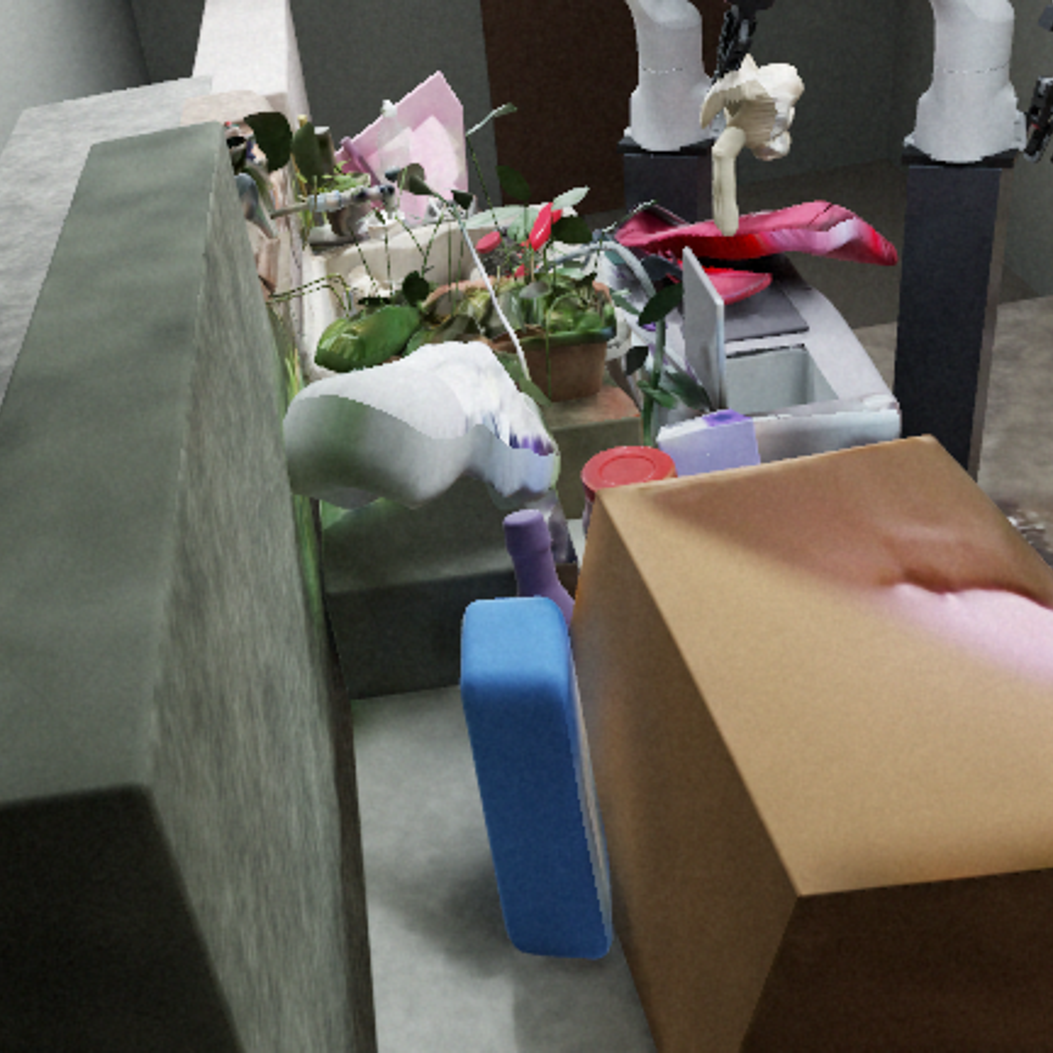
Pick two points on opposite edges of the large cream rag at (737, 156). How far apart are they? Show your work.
Physical size ≈ 23.3 cm
Edges: (719, 231), (760, 68)
Size in pixels = √((760 − 719)² + (231 − 68)²) = 168 px
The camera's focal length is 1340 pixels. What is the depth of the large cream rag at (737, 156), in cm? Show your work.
Distance = focal length × physical size ÷ size in pixels = 1340 × 23.3 ÷ 168 = 185.8 cm
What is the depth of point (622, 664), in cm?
131.8
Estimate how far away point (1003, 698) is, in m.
1.050
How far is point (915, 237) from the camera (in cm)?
227.8
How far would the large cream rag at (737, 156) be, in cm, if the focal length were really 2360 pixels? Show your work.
Distance = focal length × physical size ÷ size in pixels = 2360 × 23.3 ÷ 168 = 327.3 cm
